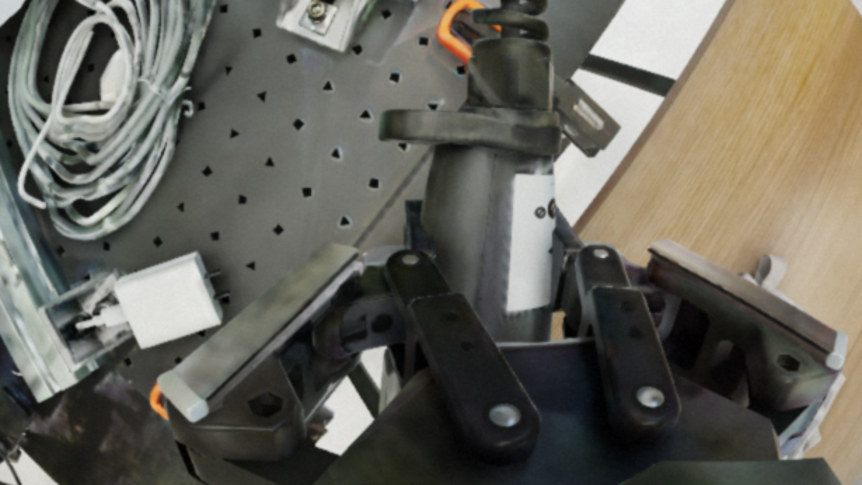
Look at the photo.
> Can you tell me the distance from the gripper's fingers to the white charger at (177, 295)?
159 mm
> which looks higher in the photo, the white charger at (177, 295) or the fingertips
the fingertips
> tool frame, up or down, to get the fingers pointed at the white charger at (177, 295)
down
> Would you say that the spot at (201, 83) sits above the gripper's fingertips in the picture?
yes
